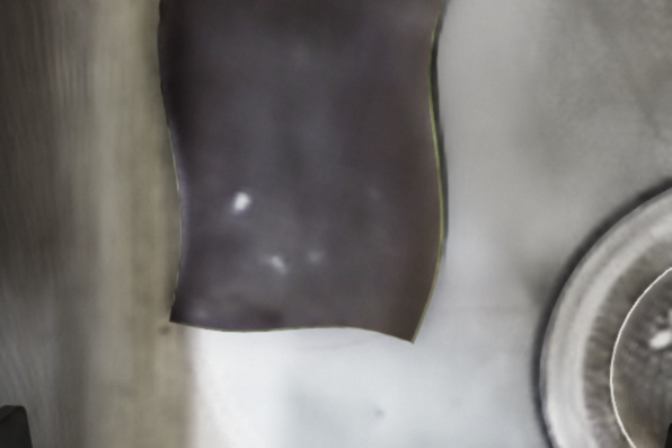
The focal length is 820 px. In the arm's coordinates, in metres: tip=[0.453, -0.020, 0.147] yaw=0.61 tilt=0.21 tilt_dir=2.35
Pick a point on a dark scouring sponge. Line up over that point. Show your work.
Dark scouring sponge: pixel (257, 34)
Going straight down, the gripper lands at: (357, 241)
Offset right in the image: about -0.026 m
Offset up in the image: about 0.054 m
Image right, in the arm's axes = (cos(yaw), sin(yaw)) = (cos(0.61), sin(0.61)) = (0.820, 0.573)
Image up, in the arm's axes = (-sin(yaw), cos(yaw)) = (-0.573, 0.820)
Move = offset right * image right + offset up * image up = -0.026 * (0.820, 0.573) + 0.054 * (-0.573, 0.820) = (-0.052, 0.029) m
Goal = tip + move = (0.453, -0.020) + (-0.052, 0.029) = (0.401, 0.009) m
Length of the move = sqrt((-0.052)^2 + 0.029^2) = 0.060 m
Lined up before moving (within 0.02 m)? 0.060 >= 0.02, so no
